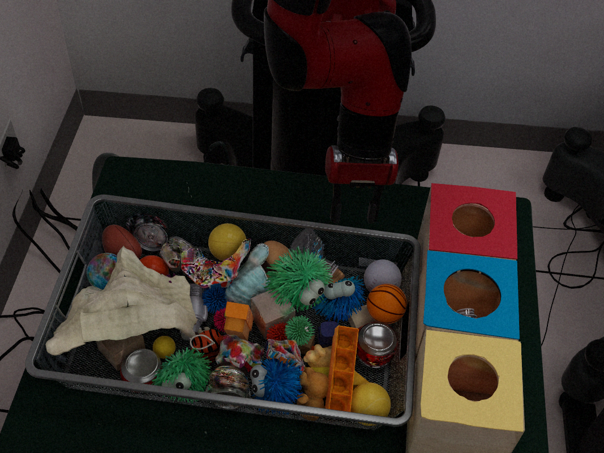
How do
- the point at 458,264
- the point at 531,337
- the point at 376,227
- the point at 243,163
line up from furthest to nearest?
the point at 243,163 > the point at 376,227 > the point at 531,337 > the point at 458,264

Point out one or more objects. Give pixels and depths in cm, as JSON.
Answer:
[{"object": "green spiky ball", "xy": [292, 274], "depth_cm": 120.2}, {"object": "colourful crumpled wrapper", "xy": [239, 352], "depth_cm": 112.7}, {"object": "grey mesh bin", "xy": [84, 230], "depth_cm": 125.6}, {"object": "wooden box", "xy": [471, 217], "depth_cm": 128.6}, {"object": "orange block", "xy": [337, 386], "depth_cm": 115.5}]

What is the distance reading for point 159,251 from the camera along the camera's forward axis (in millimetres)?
1326

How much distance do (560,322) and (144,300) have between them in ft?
4.515

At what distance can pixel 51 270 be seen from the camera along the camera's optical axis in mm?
2185

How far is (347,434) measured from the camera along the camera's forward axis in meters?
1.144

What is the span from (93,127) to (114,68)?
21.9cm

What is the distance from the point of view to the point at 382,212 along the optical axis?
4.603 feet

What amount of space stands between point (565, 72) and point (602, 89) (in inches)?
5.32

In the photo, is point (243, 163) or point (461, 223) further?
point (243, 163)

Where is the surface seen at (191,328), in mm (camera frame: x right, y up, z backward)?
(-158, -146, -1179)

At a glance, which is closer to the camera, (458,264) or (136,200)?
(458,264)

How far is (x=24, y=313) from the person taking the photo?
2099mm

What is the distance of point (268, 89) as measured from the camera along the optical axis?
175.7 centimetres

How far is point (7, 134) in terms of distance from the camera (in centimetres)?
200.0

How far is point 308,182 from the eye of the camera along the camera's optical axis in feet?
4.719

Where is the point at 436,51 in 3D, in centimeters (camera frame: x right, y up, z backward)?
(37.8, 49.0, -228.5)

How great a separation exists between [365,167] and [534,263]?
0.378 metres
